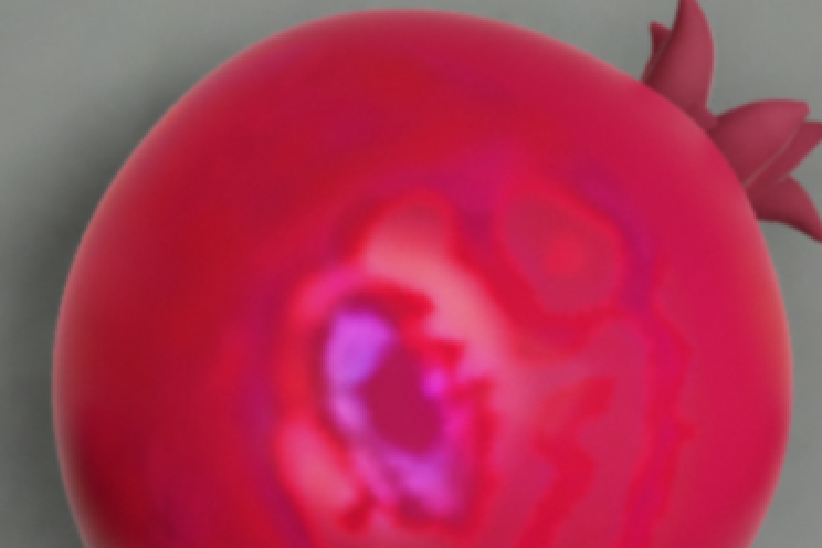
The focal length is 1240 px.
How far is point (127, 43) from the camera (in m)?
0.165
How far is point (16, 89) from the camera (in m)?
0.162
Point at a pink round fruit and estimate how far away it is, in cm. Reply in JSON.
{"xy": [392, 237], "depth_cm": 10.0}
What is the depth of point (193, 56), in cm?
16.7
